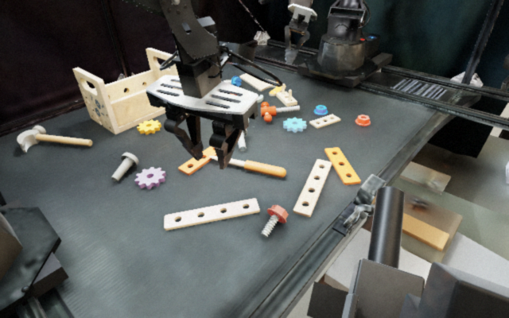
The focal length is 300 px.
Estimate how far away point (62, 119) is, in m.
0.769
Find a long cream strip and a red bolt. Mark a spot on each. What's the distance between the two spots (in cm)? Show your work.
Long cream strip: pixel (194, 219), depth: about 47.6 cm
Red bolt: pixel (281, 215), depth: about 44.8 cm
Offset in the image plane: about 13.5 cm
Depth offset = 47.6 - 44.8 = 2.8 cm
Straight-line distance = sqrt(offset in the image plane^2 + depth offset^2) = sqrt(13.5^2 + 2.8^2) = 13.8 cm
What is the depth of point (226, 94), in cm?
37.2
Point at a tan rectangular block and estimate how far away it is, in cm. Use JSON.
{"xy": [428, 230], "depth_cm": 68.1}
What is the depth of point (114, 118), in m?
0.685
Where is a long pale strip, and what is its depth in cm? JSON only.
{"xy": [321, 172], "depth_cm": 56.3}
